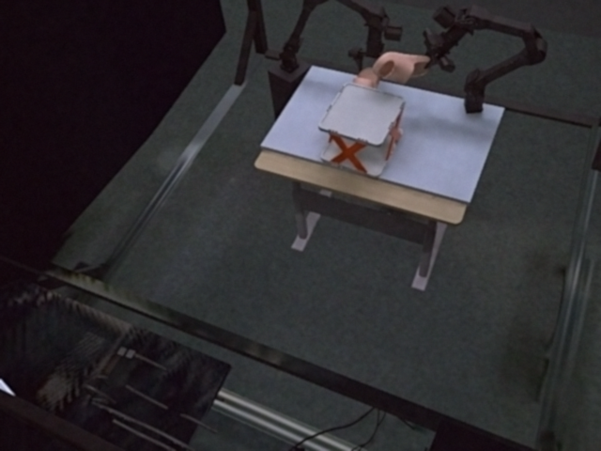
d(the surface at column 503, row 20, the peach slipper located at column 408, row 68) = 0.34 m.
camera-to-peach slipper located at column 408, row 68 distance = 1.96 m.
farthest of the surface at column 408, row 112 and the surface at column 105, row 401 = The surface at column 408, row 112.
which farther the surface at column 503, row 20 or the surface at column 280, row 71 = The surface at column 280, row 71.
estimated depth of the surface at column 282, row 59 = 2.36 m.
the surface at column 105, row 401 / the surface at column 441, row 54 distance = 1.57 m.
